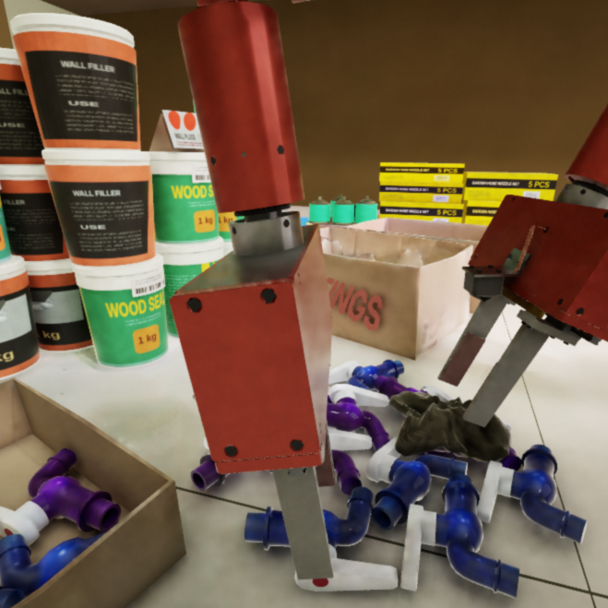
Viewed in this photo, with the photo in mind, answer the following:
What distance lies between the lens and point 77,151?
1.484 feet

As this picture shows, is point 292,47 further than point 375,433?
Yes

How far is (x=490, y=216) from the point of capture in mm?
997

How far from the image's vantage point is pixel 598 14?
1097 mm

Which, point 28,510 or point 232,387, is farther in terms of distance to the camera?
point 28,510

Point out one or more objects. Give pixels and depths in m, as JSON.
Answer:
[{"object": "blue tap", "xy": [523, 484], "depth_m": 0.316}, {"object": "purple tap", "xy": [53, 498], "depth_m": 0.300}]

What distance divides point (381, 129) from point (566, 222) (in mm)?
1145

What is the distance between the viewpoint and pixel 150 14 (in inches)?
56.94

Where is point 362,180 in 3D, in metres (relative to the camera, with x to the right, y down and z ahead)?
(0.191, -0.402, 1.398)

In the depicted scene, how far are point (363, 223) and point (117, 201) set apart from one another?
1.805 ft

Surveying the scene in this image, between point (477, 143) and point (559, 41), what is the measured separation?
0.998 feet

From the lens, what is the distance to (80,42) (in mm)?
425

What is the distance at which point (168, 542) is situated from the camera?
0.268 meters

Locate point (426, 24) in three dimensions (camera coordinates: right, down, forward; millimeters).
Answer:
(347, -785, 1218)

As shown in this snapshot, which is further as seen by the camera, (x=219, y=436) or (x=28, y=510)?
(x=28, y=510)

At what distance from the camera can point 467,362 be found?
39.7 cm

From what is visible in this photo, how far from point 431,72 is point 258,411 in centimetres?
136.1

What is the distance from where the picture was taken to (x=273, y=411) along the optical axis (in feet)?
0.504
